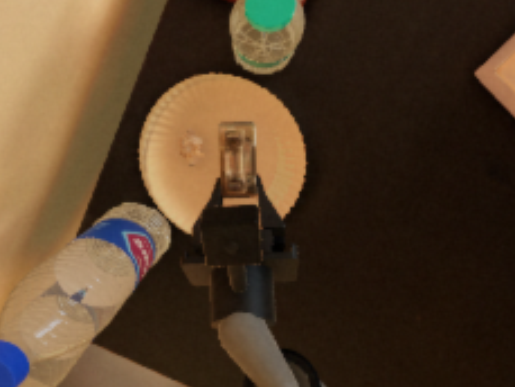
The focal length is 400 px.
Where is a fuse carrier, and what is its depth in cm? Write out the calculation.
Location: (244, 169)
Endpoints: (237, 122), (237, 198)
Size in the image = 198 - 122 = 76 px
True size: about 7.5 cm
Distance from the camera = focal length * true size / size in the image = 400 * 7.5 / 76 = 39.5 cm
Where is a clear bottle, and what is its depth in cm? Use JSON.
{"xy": [41, 320], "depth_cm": 27.1}
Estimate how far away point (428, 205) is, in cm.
49.6
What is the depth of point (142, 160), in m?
0.483
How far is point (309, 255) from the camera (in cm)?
51.7
